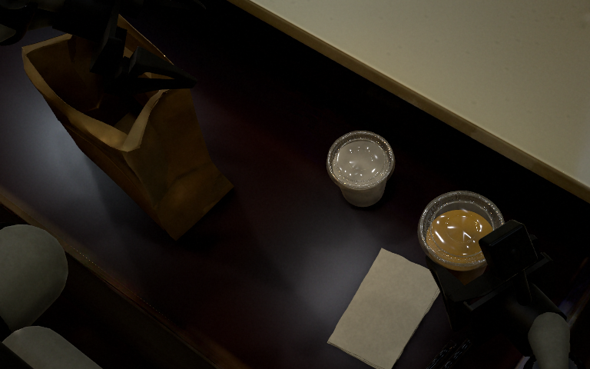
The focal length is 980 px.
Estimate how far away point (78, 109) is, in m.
1.32
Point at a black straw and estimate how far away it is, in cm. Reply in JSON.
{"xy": [465, 347], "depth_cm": 120.6}
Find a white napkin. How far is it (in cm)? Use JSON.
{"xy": [393, 324], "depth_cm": 123.2}
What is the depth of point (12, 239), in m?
0.87
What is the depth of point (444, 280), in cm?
97.9
